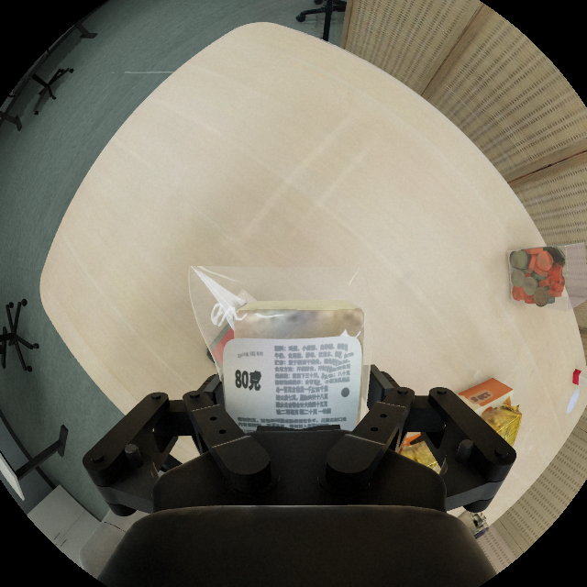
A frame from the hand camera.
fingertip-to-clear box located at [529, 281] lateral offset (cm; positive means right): 32.7
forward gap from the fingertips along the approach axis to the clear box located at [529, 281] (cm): 8.4
